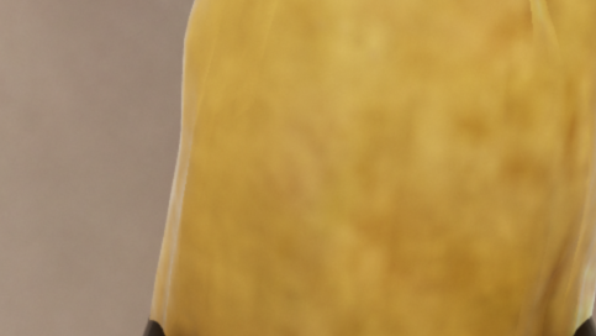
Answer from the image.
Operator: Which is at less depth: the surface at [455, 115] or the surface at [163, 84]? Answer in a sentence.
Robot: Comparing the surface at [455, 115] with the surface at [163, 84], the nearer to the camera is the surface at [455, 115].
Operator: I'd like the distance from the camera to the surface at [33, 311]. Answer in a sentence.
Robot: The distance between the lens and the surface at [33, 311] is 0.325 m.
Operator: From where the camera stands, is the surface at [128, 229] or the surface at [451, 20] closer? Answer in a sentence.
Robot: For the surface at [128, 229] versus the surface at [451, 20], closer to the camera is the surface at [451, 20].
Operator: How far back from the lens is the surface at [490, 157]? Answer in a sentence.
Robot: From the viewpoint of this photo, the surface at [490, 157] is 0.135 m away.
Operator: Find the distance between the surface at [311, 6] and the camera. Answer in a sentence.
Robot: In this image, the depth of the surface at [311, 6] is roughly 0.133 m.
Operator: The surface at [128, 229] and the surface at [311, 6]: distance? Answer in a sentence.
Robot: A straight line from the surface at [128, 229] to the surface at [311, 6] would be 0.194 m long.
